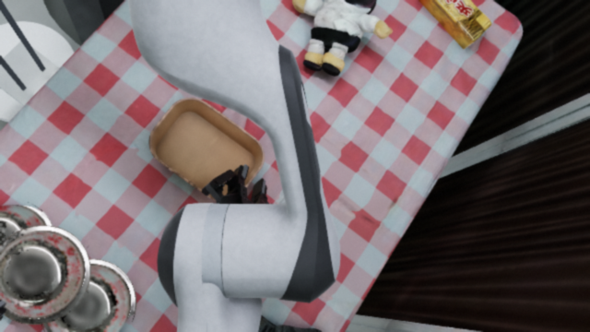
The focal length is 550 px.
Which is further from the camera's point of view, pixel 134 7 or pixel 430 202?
pixel 430 202

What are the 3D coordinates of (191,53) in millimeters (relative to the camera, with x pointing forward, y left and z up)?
(441, 82, 90)

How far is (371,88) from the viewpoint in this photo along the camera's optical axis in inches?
37.82

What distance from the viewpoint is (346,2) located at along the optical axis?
0.911m

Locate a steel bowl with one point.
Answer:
(47,272)

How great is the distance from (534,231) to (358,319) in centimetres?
51.2

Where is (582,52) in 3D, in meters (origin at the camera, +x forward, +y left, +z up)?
(1.006, -0.521, 0.207)

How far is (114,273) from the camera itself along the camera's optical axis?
81.4 centimetres

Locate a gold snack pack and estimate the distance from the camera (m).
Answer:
(459, 23), 0.970 m

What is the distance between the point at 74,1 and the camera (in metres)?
1.208

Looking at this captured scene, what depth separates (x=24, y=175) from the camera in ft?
2.703

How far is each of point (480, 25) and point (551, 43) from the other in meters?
0.210

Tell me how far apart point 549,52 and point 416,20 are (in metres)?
0.299

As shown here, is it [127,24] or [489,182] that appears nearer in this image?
[127,24]

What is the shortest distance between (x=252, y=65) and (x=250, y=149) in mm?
432

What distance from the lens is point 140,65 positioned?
2.934 ft

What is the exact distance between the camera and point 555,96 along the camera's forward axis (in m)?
1.074

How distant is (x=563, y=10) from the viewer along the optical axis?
3.470 feet

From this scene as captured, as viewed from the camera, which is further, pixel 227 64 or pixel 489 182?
pixel 489 182
